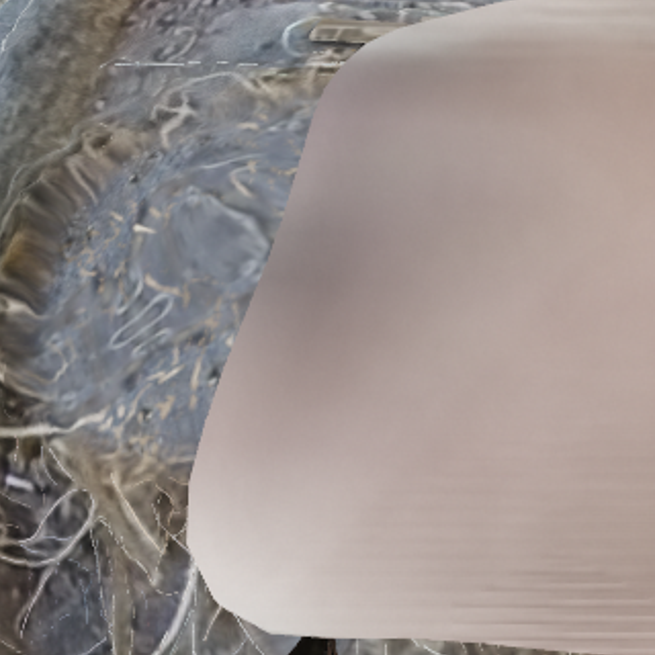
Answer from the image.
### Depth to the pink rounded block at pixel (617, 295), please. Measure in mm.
84 mm

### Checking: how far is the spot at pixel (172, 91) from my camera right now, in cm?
65.2 cm

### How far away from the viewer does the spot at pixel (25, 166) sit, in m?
0.636 m

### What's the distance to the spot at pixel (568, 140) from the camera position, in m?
0.102 m

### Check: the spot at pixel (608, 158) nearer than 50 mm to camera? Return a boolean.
False

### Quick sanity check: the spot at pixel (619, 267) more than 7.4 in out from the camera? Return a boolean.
False

